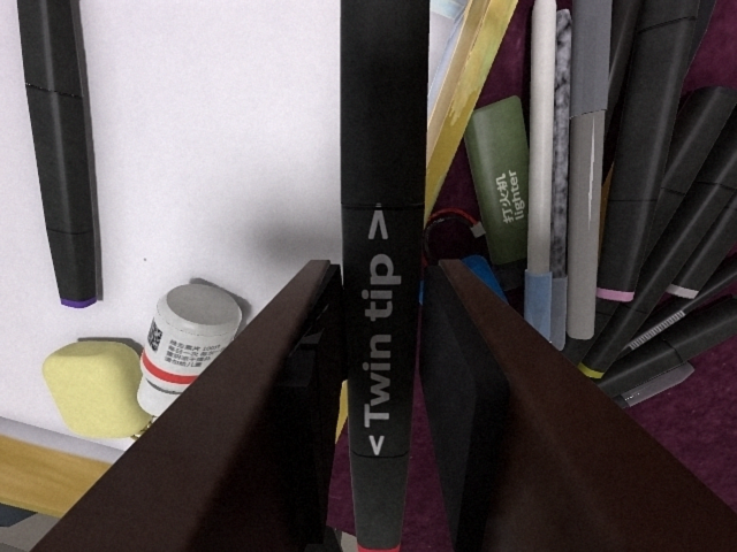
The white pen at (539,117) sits 120 millimeters from the camera.
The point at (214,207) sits 148 millimeters from the camera.
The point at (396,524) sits 83 millimeters from the camera.
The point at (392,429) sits 70 millimeters from the camera.
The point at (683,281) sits 142 millimeters from the camera.
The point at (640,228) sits 120 millimeters from the camera.
